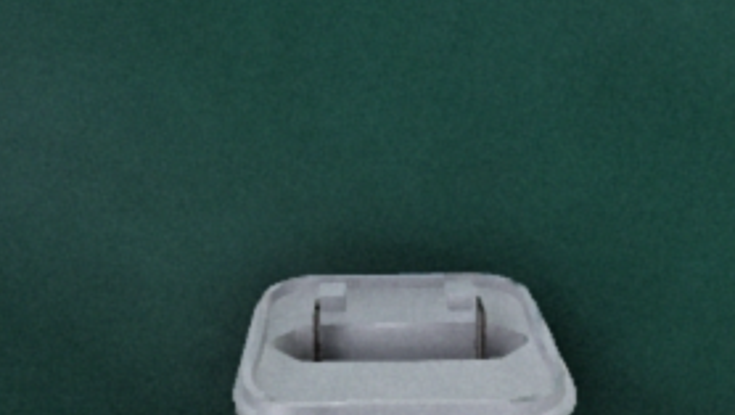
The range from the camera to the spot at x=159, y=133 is 11 cm.
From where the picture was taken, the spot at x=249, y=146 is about 11 cm away.
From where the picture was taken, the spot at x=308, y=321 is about 10 cm away.
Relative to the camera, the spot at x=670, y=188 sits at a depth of 11 cm.
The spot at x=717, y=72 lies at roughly 12 cm from the camera.
